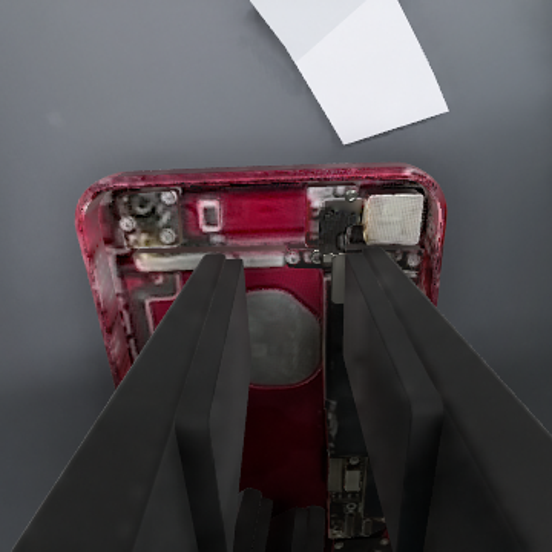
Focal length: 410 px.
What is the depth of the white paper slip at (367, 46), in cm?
6.4
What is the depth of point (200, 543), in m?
0.043
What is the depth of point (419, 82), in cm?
6.8
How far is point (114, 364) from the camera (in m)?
0.081
